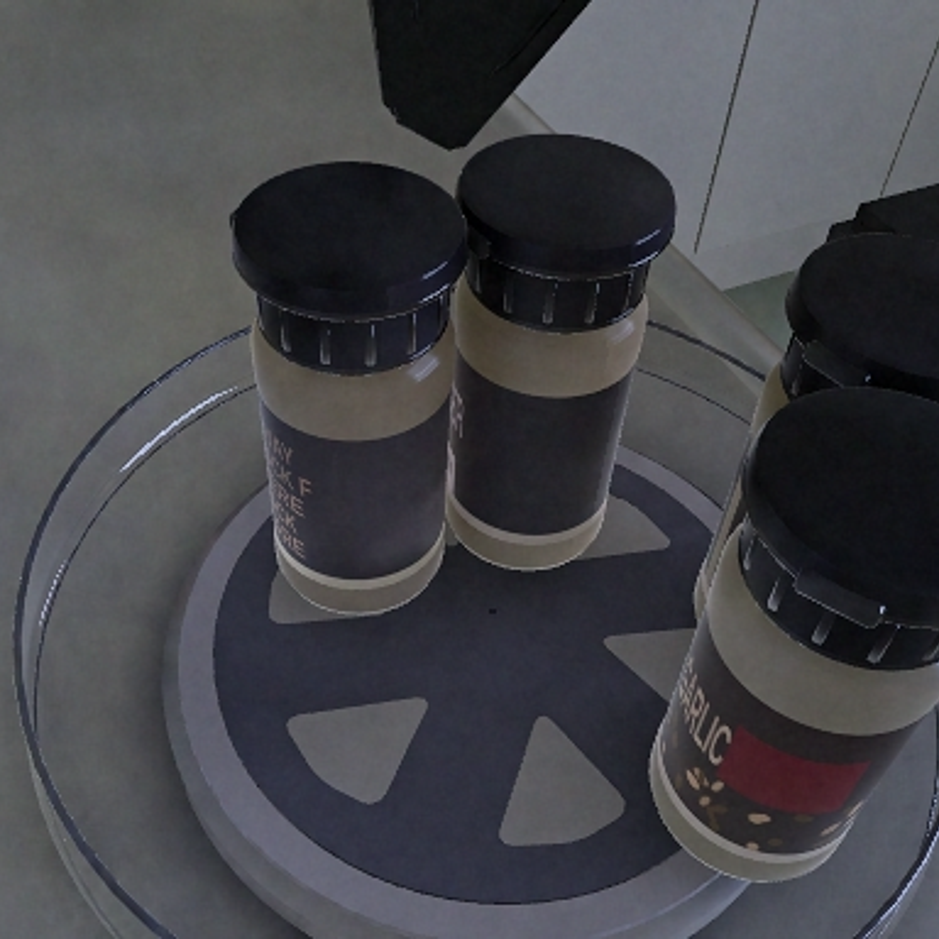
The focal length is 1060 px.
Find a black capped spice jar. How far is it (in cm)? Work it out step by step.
Pixel: (771, 754)
Opposite edges: (680, 673), (886, 772)
Apparent size = √((886 - 680)² + (772 - 673)²) = 229 px
True size ≈ 3.8 cm
Distance from the camera = focal length × true size / apparent size = 1060 × 3.8 / 229 = 17.6 cm
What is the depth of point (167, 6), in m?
0.513
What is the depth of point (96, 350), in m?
0.336
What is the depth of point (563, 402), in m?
0.219
